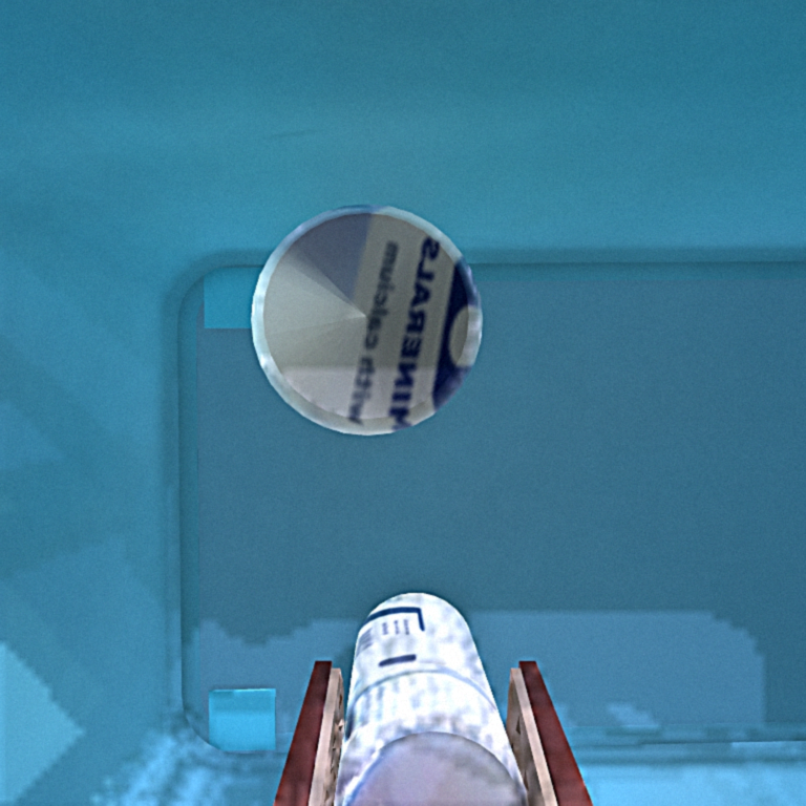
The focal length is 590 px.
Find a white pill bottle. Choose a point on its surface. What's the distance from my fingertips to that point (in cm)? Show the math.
Where the fingertips would meet: at (425, 709), depth ~ 12.7 cm
White pill bottle: at (382, 280), depth ~ 10.3 cm
Forward = object depth - fingertip depth = 10.3 - 12.7 = -2.4 cm
Right of the fingertips ~ -0.8 cm
Down from the fingertips ~ -8.7 cm
Total distance = sqrt(forward**2 + right**2 + down**2) = sqrt((-2.4)**2 + (-0.8)**2 + (-8.7)**2) = 9.1 cm
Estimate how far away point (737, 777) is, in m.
0.19
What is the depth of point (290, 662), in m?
0.20
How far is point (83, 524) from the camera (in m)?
0.15
